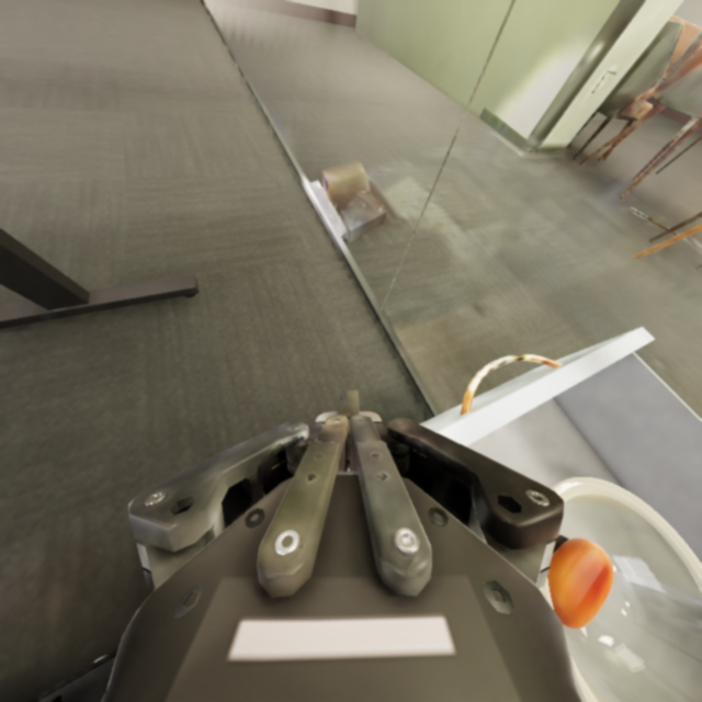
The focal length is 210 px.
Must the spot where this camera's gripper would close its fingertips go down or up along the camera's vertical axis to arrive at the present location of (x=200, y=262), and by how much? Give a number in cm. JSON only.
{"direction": "up", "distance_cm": 36.1}

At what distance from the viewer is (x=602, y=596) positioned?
0.634 feet

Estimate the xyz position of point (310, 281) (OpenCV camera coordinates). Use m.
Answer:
(-0.154, -0.269, 0.816)

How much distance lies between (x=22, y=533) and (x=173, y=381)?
14.26 inches

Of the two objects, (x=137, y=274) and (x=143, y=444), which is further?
(x=137, y=274)

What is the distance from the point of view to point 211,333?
66.1 centimetres

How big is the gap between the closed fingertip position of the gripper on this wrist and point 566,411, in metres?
0.375

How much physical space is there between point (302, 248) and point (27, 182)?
3.479 feet

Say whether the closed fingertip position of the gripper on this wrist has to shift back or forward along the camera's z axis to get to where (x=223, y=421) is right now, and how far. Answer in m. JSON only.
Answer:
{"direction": "forward", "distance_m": 0.411}

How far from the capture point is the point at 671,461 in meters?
0.240

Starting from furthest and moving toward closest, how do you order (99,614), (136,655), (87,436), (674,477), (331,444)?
1. (87,436)
2. (99,614)
3. (674,477)
4. (331,444)
5. (136,655)

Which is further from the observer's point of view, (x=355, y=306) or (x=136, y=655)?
(x=355, y=306)

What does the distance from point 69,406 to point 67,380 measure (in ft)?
0.249

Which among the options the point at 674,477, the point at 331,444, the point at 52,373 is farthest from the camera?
the point at 52,373

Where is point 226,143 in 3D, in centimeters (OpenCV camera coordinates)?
(-67.5, -112.6, 114.6)

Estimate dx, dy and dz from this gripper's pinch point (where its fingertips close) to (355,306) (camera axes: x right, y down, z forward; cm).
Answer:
(2.0, -20.5, 64.7)

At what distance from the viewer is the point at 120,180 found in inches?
35.23

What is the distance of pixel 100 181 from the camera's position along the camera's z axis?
87.4 cm

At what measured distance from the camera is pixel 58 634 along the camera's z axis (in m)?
0.374

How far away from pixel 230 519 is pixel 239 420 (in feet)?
1.866

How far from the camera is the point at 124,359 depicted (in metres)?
0.590

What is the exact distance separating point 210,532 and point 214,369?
0.660 metres

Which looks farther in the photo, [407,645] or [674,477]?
[674,477]

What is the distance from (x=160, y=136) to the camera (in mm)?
1079

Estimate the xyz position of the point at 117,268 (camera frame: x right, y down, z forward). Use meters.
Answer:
(-0.783, -0.278, 0.711)

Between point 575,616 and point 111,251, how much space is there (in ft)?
4.265

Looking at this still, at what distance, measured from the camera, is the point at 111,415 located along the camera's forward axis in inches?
20.79
